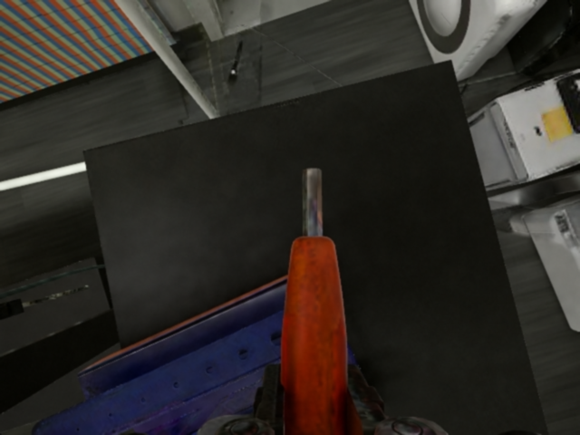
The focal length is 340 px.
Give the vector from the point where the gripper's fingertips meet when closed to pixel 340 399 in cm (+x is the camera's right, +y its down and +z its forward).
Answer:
(0.6, -1.0, -2.0)

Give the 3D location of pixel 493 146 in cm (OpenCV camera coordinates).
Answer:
(56.9, -19.9, 95.0)

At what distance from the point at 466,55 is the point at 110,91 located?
49.51 inches

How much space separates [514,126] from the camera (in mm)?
845

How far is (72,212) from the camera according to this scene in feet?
4.28

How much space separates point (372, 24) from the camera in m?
1.26

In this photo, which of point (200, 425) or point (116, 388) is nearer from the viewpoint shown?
point (116, 388)

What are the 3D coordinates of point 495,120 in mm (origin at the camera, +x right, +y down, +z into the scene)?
(539, -253, 892)

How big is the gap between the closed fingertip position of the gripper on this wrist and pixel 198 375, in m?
0.11

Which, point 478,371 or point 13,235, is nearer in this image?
point 478,371

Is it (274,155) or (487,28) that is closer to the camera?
(274,155)

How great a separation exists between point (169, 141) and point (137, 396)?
0.19m

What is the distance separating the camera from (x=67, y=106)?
132.2cm

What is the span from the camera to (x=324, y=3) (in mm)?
1275

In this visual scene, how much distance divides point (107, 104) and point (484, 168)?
1.36 metres

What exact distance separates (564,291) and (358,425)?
1.39 m

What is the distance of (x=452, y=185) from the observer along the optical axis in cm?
27.1

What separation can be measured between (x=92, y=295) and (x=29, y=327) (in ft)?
0.69

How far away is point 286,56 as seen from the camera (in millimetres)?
1276

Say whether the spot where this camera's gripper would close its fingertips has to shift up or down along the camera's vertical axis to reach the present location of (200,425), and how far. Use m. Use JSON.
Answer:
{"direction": "down", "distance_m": 0.111}

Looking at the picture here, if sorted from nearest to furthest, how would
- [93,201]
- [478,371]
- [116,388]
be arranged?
[116,388] < [478,371] < [93,201]

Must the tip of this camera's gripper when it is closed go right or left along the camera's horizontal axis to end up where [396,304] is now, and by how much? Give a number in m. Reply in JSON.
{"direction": "right", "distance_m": 0.078}

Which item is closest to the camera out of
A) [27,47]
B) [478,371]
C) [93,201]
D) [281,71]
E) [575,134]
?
[478,371]

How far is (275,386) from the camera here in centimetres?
9.0

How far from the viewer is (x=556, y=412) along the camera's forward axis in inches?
45.86

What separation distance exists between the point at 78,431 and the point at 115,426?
23 mm

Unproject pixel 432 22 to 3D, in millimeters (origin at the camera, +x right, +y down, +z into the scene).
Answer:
(462, -632, 1100)
